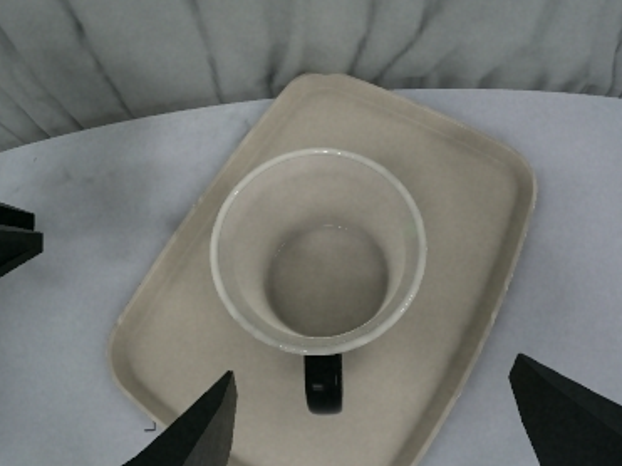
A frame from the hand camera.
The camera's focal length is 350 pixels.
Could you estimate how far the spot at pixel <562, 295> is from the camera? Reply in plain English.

Maybe 174mm.

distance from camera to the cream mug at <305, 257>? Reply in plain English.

Roughly 191mm.

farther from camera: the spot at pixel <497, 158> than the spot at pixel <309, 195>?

yep

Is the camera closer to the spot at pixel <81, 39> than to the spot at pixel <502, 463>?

nope

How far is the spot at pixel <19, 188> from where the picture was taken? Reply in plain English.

About 246mm from the camera.

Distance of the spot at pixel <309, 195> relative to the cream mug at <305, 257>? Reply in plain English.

Roughly 41mm.

